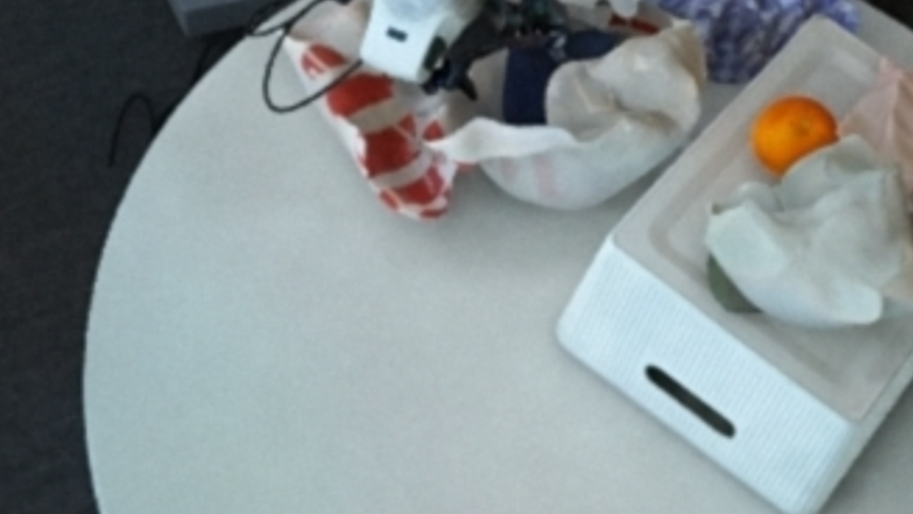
[request] Would the light grey cloth at (x=855, y=219) go between two walls 8cm apart? Yes or no?
[reply] no
[request] So how far away from us is the orange fruit in this picture, in cm? Roughly is fine.
[reply] 182
